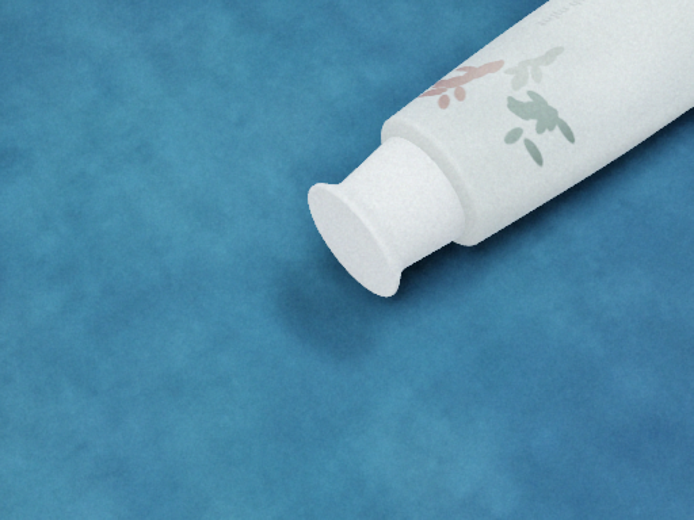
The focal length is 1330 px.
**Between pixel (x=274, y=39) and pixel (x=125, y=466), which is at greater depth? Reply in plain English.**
Comparing how far pixel (x=274, y=39) and pixel (x=125, y=466) are from the camera, the farther is pixel (x=274, y=39).

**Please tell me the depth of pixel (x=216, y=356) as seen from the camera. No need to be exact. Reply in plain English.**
Pixel (x=216, y=356) has a depth from the camera of 0.30 m.

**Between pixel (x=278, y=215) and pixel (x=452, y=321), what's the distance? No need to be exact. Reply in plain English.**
The distance separating pixel (x=278, y=215) and pixel (x=452, y=321) is roughly 0.05 m.

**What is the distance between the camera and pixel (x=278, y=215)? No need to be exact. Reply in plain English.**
From the lens, pixel (x=278, y=215) is about 0.32 m away.

